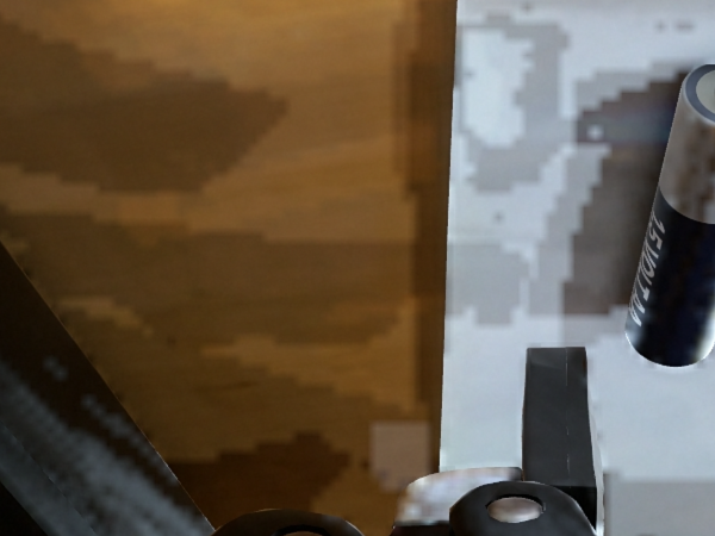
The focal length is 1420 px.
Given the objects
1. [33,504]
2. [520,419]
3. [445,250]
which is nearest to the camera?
[33,504]

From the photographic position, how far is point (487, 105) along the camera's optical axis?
0.629 ft

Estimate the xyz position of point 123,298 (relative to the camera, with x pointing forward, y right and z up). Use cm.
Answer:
(23.3, -3.8, -0.5)

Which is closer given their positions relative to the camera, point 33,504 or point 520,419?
point 33,504

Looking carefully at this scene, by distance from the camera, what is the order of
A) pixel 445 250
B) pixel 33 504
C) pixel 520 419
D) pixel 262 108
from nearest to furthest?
1. pixel 33 504
2. pixel 262 108
3. pixel 445 250
4. pixel 520 419

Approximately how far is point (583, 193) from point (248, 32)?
0.054 meters

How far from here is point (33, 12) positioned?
190mm

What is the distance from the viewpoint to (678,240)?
196 mm

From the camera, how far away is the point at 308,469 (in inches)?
10.56

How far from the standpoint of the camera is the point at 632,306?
0.703ft

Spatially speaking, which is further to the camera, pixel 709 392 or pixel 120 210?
pixel 709 392

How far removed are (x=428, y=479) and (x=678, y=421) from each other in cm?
12.1

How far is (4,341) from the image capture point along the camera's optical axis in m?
0.201

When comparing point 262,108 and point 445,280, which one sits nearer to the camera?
point 262,108

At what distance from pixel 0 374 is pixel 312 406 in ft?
0.231

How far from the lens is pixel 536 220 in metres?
0.211

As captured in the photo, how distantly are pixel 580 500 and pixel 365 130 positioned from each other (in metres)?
0.088

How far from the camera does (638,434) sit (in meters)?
0.251

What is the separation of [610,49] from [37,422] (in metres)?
0.095

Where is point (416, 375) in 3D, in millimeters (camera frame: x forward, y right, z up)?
(245, 10, -19)

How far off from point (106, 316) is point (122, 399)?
23 millimetres

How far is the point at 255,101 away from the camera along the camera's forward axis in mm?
200

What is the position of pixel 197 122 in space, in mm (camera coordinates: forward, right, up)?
(203, -23, 21)
